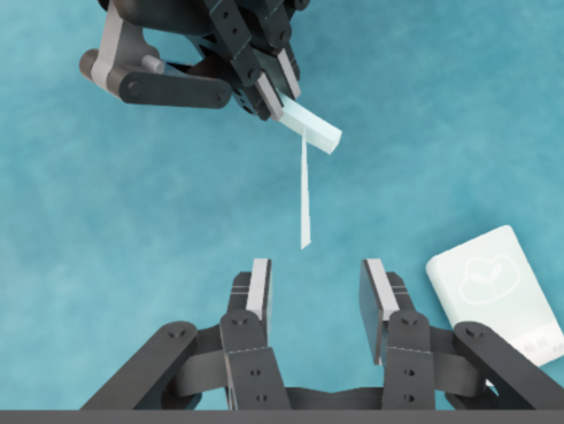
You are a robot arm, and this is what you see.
[request] Depth of the folded paper note located at (304, 212) from the viewer?
A: 26.2 centimeters
B: 46.1 centimeters
C: 14.9 centimeters
[reply] A
[request] Depth of the spot at pixel (354, 348) from the viewer?
A: 54.8 centimeters
B: 10.7 centimeters
C: 18.4 centimeters
D: 31.8 centimeters
[reply] D
[request] Depth of the spot at pixel (496, 145) from the viewer?
A: 34.4 centimeters
B: 48.5 centimeters
C: 24.4 centimeters
D: 68.4 centimeters
[reply] A
[request] Depth of the spot at pixel (10, 110) from the viewer?
A: 35.1 centimeters
B: 22.9 centimeters
[reply] A
[request] Depth of the spot at pixel (21, 421) from the viewer?
A: 1.8 centimeters
B: 3.7 centimeters
C: 0.9 centimeters
D: 7.6 centimeters
[reply] B
[request] Depth of the spot at pixel (2, 334) from the viewer?
A: 32.1 centimeters
B: 64.0 centimeters
[reply] A
[request] Estimate how far from the lens the spot at pixel (486, 7) is.
A: 36.4 centimeters
B: 59.4 centimeters
C: 97.0 centimeters
D: 158.2 centimeters
[reply] A
[request] Guess how far the spot at pixel (377, 305) is from the lens.
A: 16.9 centimeters
B: 56.5 centimeters
C: 30.9 centimeters
[reply] A
